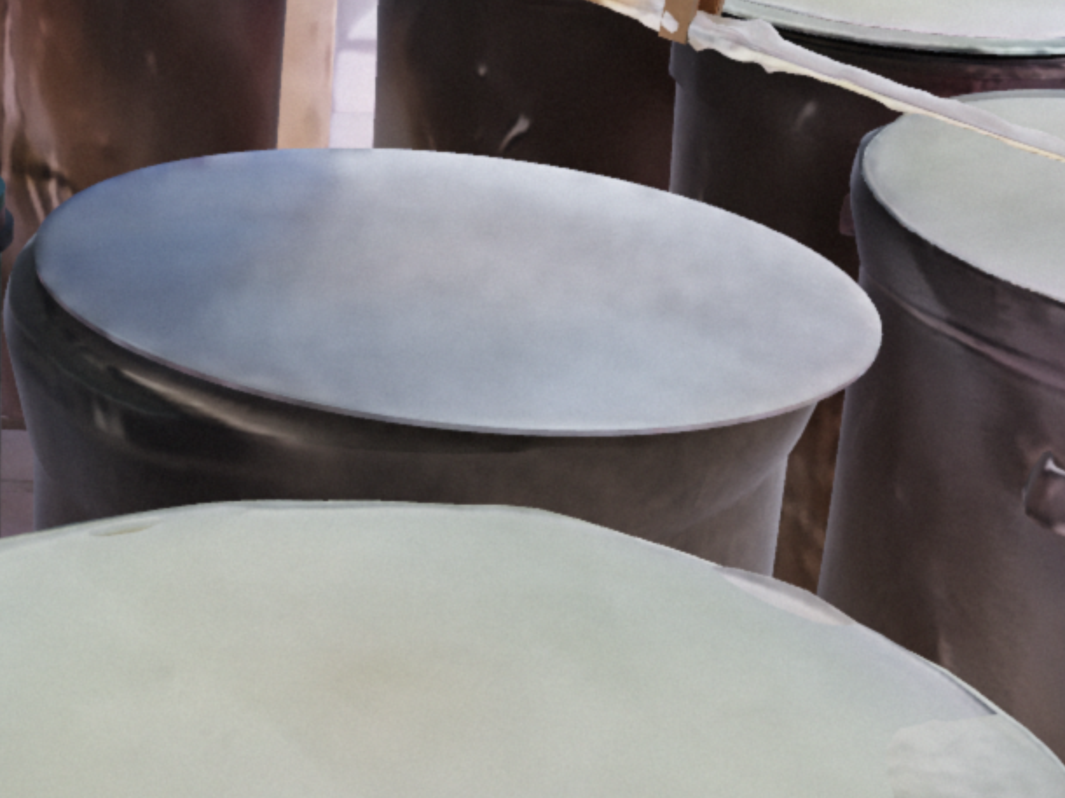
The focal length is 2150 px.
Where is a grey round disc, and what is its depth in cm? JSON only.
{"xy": [634, 311], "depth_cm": 95.6}
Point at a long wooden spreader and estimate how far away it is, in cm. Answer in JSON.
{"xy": [707, 32], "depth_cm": 95.4}
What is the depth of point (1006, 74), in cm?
152.1
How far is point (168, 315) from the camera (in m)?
0.91
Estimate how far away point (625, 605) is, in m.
0.71
